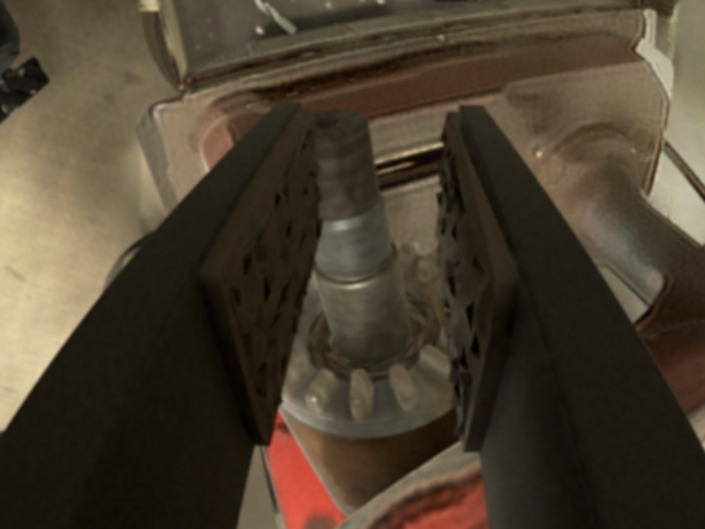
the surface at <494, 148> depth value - 2.2 in
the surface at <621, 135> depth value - 10.4 in
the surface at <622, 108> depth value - 9.9 in
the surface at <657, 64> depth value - 9.4 in
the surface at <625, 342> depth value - 1.1 in
